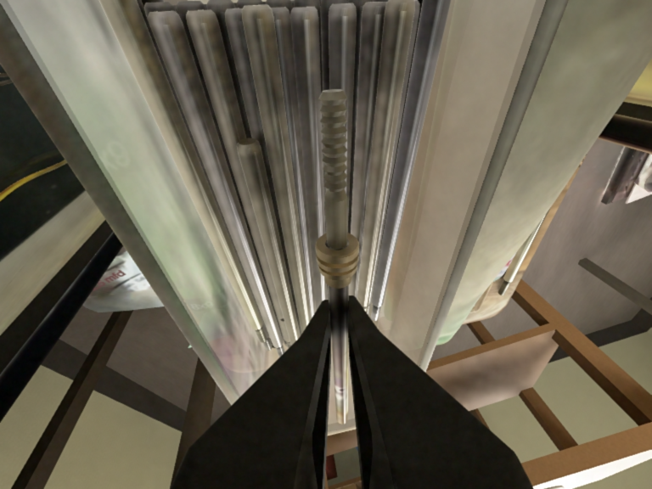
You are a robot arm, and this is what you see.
Tell me the distance from the camera to the silver rod located at (334, 245). Use a full sentence. Answer: The distance from the camera to the silver rod located at (334, 245) is 0.083 m.
In this photo, does the point at (569, 469) lie less than 0.2 m from the point the shot was taken from? Answer: no
Is the point at (607, 41) nearer to the camera than the point at (170, 115), or the other way round? Use a full sentence. Answer: Of the point at (170, 115) and the point at (607, 41), the camera is closer to the point at (170, 115).
distance camera the point at (276, 250)
Use a full sentence. Answer: Measured from the camera, the point at (276, 250) is 0.117 m away.
Is the point at (525, 238) more than 0.08 m from where the picture was taken? Answer: yes
